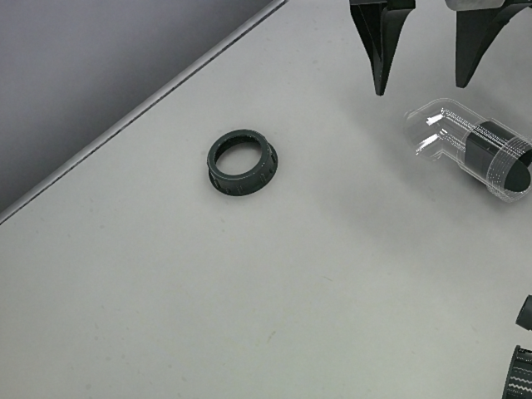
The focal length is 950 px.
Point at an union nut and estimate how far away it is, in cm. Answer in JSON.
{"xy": [241, 188], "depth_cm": 89.9}
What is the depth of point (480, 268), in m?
0.801
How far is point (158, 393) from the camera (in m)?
0.809
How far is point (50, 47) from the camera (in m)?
0.946
